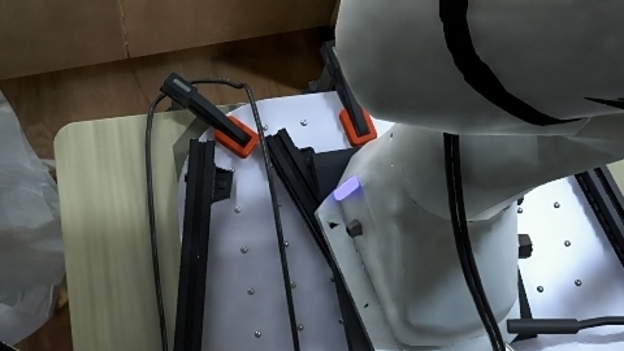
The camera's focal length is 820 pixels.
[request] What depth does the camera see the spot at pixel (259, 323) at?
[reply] About 0.753 metres.
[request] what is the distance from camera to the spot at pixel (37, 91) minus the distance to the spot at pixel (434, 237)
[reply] About 0.977 metres.
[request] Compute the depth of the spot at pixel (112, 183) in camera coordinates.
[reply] About 0.777 metres.
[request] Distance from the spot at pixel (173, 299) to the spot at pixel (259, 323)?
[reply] About 0.083 metres.
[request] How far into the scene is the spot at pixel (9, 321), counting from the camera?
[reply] About 1.309 metres.
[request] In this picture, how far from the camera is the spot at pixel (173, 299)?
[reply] About 0.753 metres.
